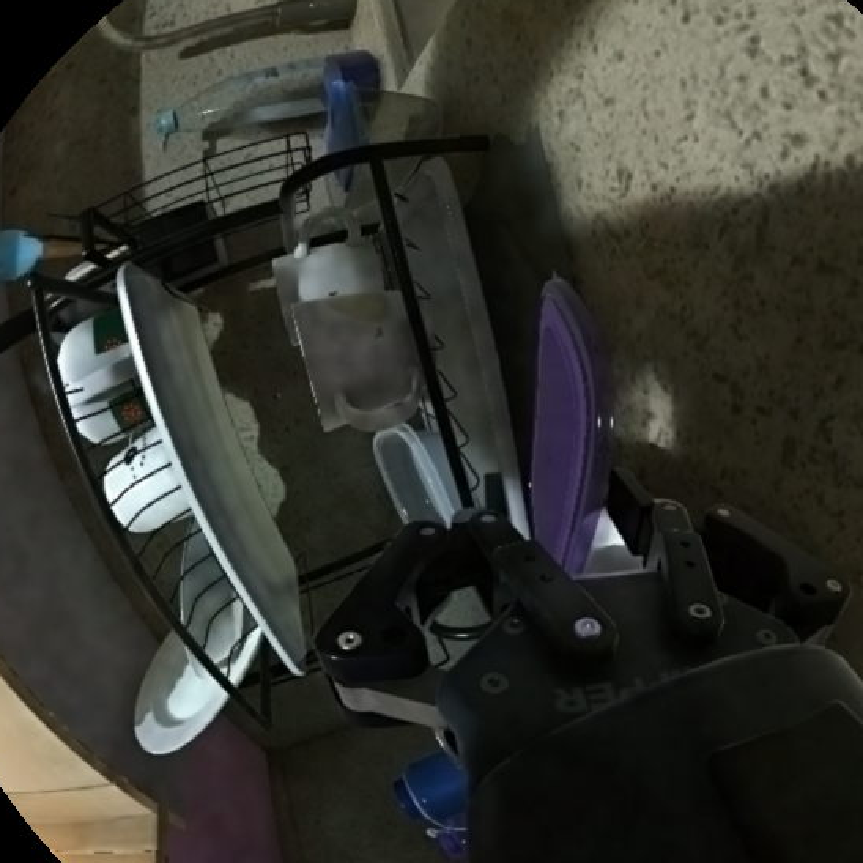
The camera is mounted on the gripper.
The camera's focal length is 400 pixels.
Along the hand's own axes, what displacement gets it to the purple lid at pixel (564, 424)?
right: 0.9 cm, up: 2.2 cm and forward: 2.6 cm
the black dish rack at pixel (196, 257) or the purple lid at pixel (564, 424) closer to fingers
purple lid
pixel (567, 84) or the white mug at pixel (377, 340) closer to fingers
white mug at pixel (377, 340)
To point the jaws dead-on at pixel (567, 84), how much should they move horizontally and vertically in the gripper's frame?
right: 1.7 cm and up: 21.2 cm
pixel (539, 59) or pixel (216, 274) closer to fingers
pixel (539, 59)
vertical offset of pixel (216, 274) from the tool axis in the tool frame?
up: 14.5 cm
